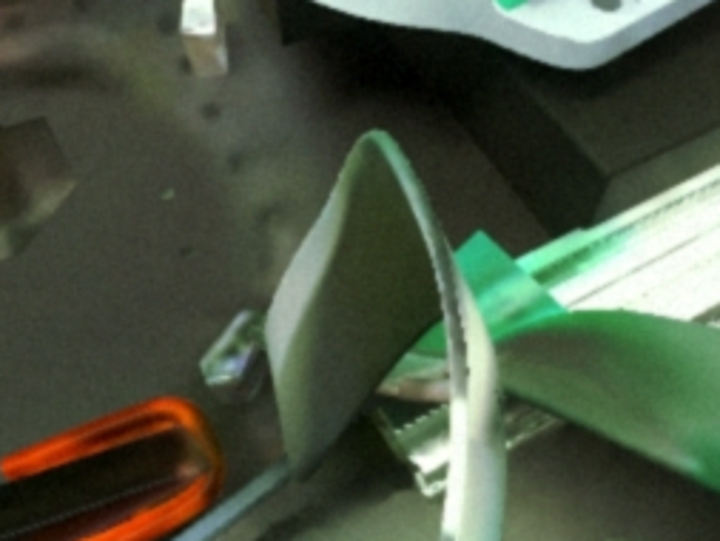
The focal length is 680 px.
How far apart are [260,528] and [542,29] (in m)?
0.144

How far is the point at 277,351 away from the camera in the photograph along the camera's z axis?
145 mm

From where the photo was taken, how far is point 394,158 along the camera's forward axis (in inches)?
3.59

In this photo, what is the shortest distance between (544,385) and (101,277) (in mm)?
136

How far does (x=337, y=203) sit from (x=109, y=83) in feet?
0.565

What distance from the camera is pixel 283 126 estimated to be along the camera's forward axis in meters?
0.244

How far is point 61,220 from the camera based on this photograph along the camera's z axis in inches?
8.84

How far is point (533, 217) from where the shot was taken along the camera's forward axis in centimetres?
22.2

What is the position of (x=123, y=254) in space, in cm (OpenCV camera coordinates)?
(-7.2, -0.6, 21.8)

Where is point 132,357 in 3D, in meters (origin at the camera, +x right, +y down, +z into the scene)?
(-0.063, 0.023, 0.200)

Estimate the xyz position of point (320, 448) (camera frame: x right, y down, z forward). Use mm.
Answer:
(-7, 33, 133)

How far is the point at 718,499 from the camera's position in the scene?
0.176 meters

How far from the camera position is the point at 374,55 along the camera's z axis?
26.3cm

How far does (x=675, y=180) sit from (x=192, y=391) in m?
0.155

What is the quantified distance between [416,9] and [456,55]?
0.147ft

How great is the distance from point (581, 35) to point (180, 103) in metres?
0.147

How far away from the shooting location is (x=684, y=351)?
6.52 inches

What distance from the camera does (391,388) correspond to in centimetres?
14.8
